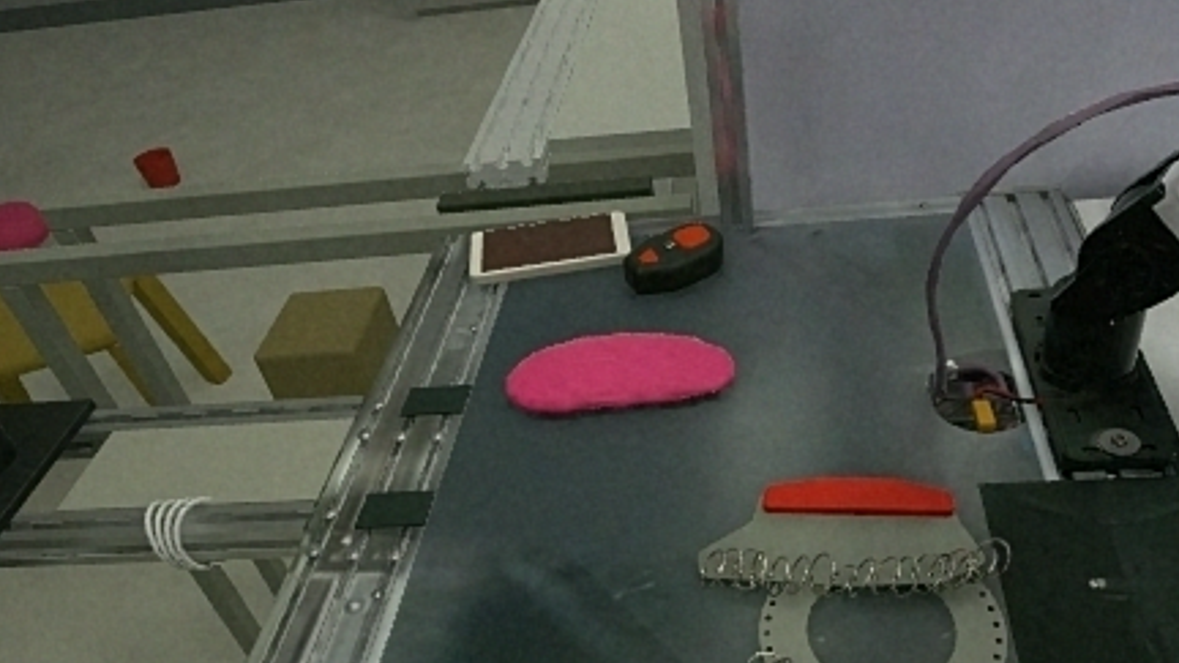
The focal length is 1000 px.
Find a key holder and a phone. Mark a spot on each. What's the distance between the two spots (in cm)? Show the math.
Key holder: pixel (855, 536), depth: about 62.8 cm
Phone: pixel (579, 252), depth: about 91.4 cm
Offset in the image plane: about 31.3 cm
Depth offset = 91.4 - 62.8 = 28.6 cm
Distance = sqrt(offset in the image plane^2 + depth offset^2) = sqrt(31.3^2 + 28.6^2) = 42.4 cm
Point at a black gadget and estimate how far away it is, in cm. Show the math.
Pixel: (683, 266)
Edge pixels: (625, 279), (722, 240)
Size in the image = sqrt((722 - 625)^2 + (279 - 240)^2) = 105 px
Real size: about 9.1 cm
Distance = focal length * real size / size in the image = 1000 * 9.1 / 105 = 86.7 cm
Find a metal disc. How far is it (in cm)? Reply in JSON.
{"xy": [970, 623], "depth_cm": 57.3}
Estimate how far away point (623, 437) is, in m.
0.734
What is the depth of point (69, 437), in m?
0.812
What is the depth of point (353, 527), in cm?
70.1
